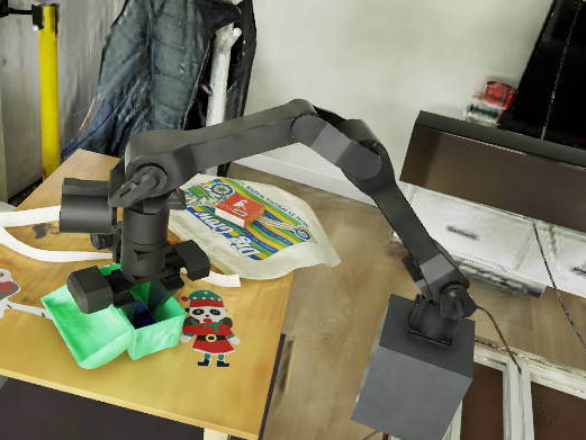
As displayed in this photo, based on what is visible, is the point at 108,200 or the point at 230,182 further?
the point at 230,182

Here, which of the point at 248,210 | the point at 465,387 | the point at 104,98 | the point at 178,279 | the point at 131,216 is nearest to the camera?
the point at 131,216

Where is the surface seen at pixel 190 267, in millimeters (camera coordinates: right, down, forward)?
(-137, 63, 805)

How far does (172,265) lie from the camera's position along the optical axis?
2.664 ft

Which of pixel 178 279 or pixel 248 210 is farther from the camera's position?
pixel 248 210

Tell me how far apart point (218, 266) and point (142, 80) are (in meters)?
0.546

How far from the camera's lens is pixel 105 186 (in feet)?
2.292

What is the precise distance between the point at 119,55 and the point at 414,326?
0.876 metres

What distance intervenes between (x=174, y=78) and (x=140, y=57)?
11.2cm

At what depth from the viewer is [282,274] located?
101.2 cm

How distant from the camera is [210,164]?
0.698 m

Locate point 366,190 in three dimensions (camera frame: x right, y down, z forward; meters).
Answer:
(0.089, -0.036, 0.750)

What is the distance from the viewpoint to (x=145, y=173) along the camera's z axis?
2.173 feet

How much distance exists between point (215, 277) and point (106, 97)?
2.013 feet

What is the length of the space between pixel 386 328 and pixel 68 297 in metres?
0.483

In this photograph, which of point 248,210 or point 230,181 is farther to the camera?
point 230,181

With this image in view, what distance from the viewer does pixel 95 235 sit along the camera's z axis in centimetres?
77.9

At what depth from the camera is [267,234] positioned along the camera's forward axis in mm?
1107

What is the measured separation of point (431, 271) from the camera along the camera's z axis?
85.9 centimetres

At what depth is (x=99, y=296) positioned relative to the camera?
72.7 centimetres

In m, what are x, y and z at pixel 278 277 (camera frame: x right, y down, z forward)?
(-0.024, 0.095, 1.002)

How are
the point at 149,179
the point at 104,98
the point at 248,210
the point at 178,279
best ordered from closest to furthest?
1. the point at 149,179
2. the point at 178,279
3. the point at 248,210
4. the point at 104,98

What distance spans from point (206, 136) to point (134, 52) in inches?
29.44
